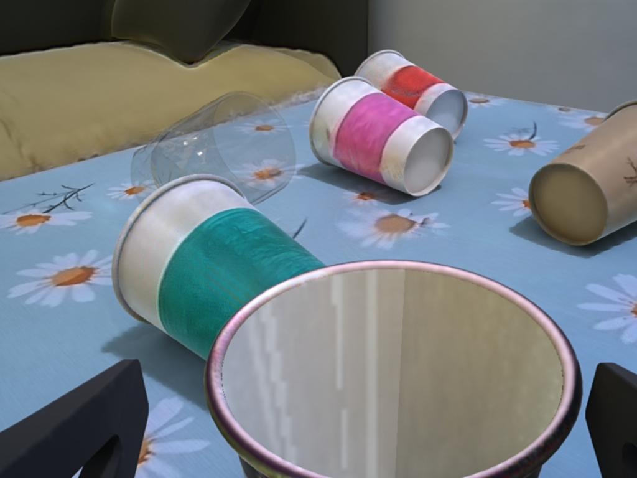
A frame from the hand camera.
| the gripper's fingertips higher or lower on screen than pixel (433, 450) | Higher. |
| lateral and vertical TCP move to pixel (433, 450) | 23 millimeters right, then 54 millimeters down. |
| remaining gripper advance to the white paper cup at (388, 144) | 303 millimeters. |
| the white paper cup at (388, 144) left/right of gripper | Right. |
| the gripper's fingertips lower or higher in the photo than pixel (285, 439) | Higher. |
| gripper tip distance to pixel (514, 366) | 45 millimeters. |
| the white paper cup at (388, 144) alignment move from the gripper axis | 29 millimeters right, then 53 millimeters down. |
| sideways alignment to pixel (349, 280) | 2 millimeters left. |
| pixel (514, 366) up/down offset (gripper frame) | 13 millimeters down. |
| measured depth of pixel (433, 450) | 170 millimeters. |
